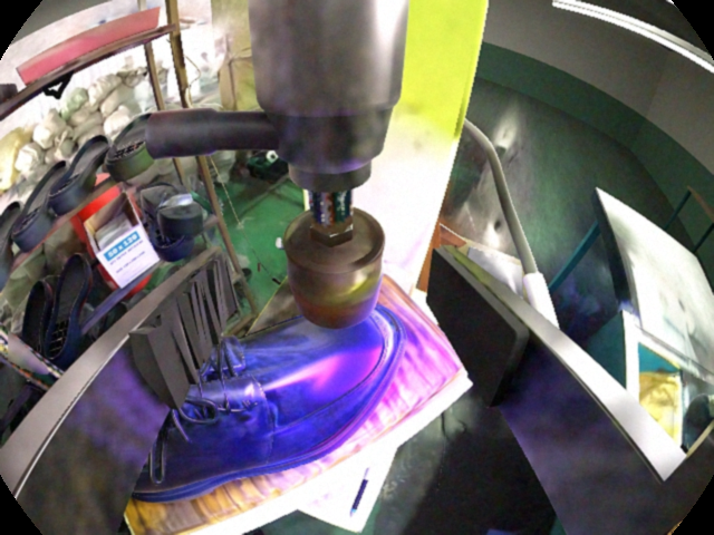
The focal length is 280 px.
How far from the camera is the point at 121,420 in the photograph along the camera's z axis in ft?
0.10

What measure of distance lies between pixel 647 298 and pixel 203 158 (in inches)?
46.47

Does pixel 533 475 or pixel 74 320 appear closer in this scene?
pixel 74 320

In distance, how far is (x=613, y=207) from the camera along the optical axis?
802mm

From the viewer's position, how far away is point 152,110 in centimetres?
126.4

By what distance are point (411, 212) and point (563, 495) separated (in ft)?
1.02

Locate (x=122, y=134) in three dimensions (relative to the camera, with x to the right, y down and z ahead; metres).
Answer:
(-0.504, -0.286, 0.416)

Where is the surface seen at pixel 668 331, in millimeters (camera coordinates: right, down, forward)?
(872, 179, 433)

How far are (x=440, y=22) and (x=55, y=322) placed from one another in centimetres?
78.3

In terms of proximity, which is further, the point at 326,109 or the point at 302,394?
the point at 302,394

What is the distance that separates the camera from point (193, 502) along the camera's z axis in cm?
15.9

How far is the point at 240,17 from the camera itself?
1156 mm

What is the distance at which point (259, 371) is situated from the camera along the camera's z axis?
6.54 inches

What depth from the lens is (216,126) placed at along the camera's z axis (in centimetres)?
6.1

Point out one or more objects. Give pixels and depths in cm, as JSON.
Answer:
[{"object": "black shoe sole", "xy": [39, 227], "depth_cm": 22.6}, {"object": "brown sole rack", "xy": [146, 36], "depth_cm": 24.2}, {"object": "white flat board", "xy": [662, 270], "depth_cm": 59.3}]

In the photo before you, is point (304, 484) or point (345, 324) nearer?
point (345, 324)

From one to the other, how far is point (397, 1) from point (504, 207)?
0.17 meters

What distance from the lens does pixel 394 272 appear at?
0.40 meters
